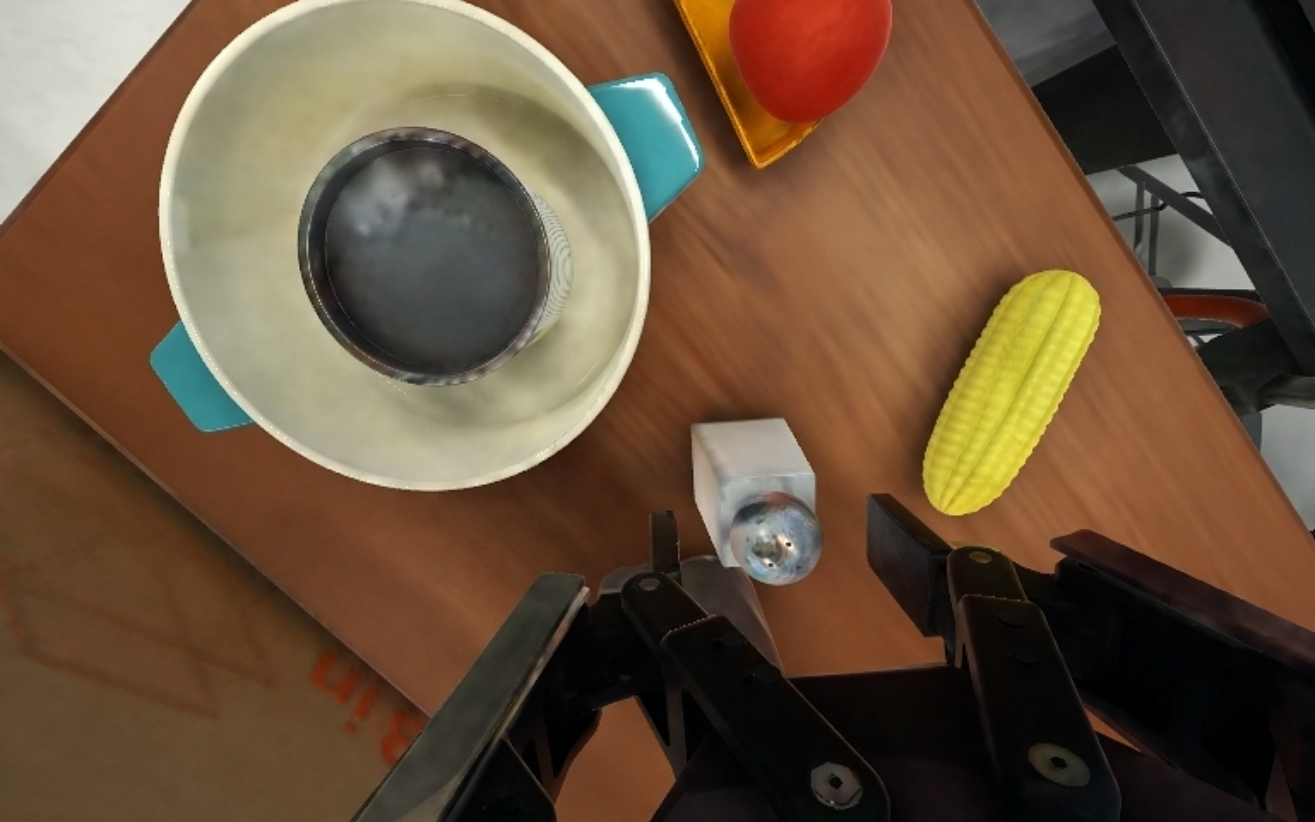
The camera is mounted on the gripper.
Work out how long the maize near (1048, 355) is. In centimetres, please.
Roughly 9.1 cm

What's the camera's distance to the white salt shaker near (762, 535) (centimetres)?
Roughly 14.6 cm

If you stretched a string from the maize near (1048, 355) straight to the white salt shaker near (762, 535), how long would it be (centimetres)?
Roughly 11.8 cm

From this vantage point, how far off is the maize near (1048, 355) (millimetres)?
Roughly 183 mm

